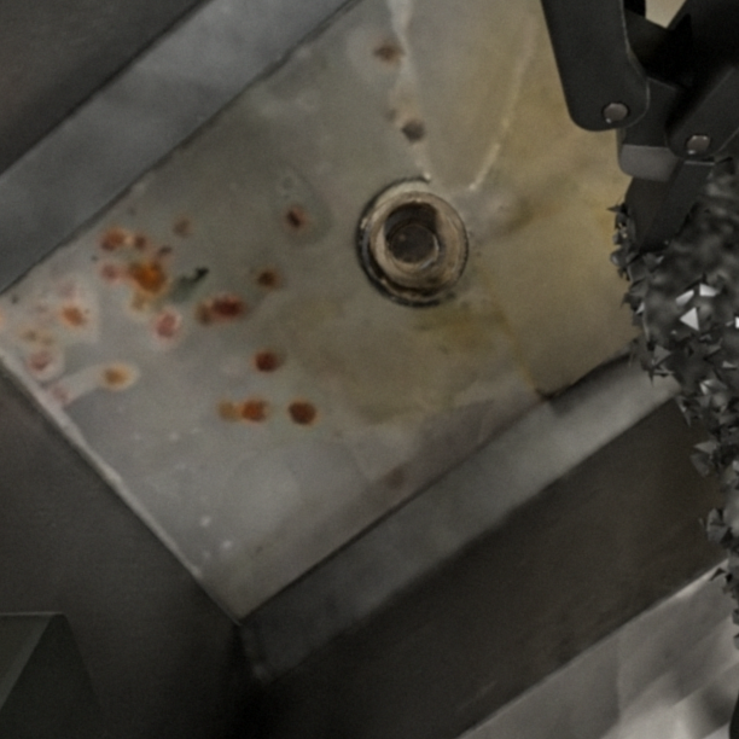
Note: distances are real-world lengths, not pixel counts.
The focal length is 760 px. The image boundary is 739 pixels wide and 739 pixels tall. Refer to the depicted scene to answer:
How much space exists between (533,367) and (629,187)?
0.381 metres

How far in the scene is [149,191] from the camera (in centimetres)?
55.0

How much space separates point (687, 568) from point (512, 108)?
13.28 inches

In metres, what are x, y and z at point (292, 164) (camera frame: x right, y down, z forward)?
(-0.051, -0.140, 0.545)

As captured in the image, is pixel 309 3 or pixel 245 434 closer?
pixel 309 3

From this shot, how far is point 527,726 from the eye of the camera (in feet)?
1.144

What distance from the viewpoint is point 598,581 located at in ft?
1.260

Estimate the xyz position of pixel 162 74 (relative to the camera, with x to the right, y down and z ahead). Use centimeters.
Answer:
(-13.1, -18.9, 52.0)

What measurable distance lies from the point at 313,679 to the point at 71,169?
38.5 cm

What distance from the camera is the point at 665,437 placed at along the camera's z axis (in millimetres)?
477

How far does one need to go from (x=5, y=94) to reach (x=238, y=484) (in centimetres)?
29.3

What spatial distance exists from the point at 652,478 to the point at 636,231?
298mm

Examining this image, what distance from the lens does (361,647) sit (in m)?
0.522

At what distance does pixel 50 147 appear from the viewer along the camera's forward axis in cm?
52.8

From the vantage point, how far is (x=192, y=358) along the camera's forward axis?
572mm

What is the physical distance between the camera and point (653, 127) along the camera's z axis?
5.81 inches

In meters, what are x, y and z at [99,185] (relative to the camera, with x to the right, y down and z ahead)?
(-0.181, -0.124, 0.546)

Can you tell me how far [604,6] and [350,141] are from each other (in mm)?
436

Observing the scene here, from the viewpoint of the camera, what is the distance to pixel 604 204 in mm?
540
